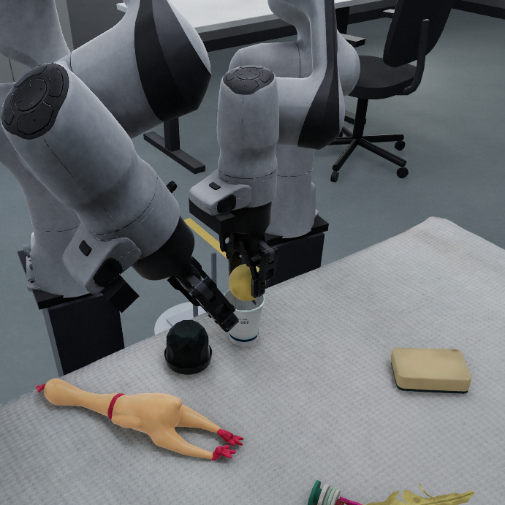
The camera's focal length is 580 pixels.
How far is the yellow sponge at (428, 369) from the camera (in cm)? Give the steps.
True size ≈ 11.8 cm
Endpoints: (392, 369), (469, 371)
Size in pixels = sqrt((469 - 392)^2 + (371 - 369)^2) = 77 px
Distance = focal length * true size / size in pixels = 580 * 11.8 / 77 = 88.9 cm
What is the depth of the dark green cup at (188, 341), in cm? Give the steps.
True size ≈ 8.1 cm
Endpoints: (188, 320), (188, 368)
Size in pixels = 368 - 320 = 48 px
Distance = focal length * true size / size in pixels = 580 * 8.1 / 48 = 97.9 cm
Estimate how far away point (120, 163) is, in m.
0.503
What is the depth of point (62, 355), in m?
1.209
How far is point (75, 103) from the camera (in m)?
0.461
